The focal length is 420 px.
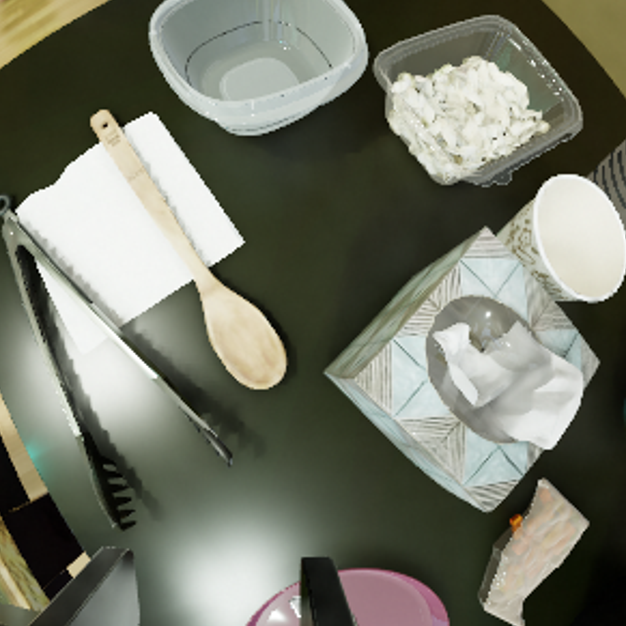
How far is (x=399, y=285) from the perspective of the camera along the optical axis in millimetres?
339

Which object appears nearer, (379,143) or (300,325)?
(300,325)

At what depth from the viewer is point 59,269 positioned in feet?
0.985

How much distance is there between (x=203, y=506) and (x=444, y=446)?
0.690 ft

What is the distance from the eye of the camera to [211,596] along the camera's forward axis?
29.6 cm

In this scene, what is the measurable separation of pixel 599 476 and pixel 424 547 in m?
0.199

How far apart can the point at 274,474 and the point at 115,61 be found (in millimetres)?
433

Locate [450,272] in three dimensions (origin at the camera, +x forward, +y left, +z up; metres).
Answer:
(0.207, -0.071, 0.021)

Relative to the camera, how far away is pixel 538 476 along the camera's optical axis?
0.330m

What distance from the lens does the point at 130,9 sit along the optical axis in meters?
0.357

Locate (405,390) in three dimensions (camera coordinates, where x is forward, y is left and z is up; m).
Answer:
(0.197, -0.045, -0.037)

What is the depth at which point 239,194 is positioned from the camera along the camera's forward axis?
33.8 cm

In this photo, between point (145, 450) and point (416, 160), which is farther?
point (416, 160)

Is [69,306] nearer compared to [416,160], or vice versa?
[69,306]

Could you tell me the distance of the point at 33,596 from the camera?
242mm

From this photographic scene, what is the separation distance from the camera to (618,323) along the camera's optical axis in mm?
355

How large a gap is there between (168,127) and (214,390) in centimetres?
24.0
